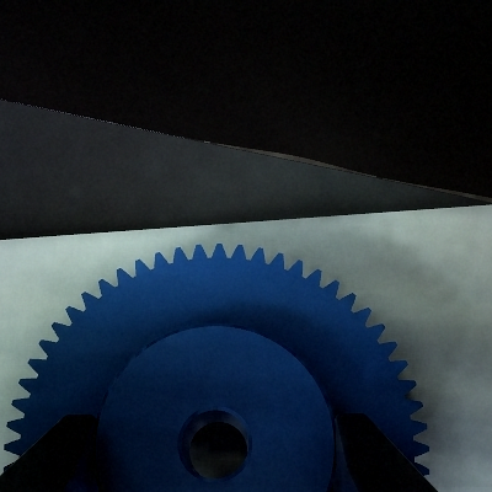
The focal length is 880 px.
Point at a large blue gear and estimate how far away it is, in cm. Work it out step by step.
Pixel: (197, 364)
Endpoints: (30, 367), (405, 367)
Size in the image = 405 - 30 = 375 px
True size ≈ 5.6 cm
Depth = focal length * true size / size in the image = 880 * 5.6 / 375 = 13.1 cm
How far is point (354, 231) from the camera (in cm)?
16.4
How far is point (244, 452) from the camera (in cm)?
15.4
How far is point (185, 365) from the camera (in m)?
0.122
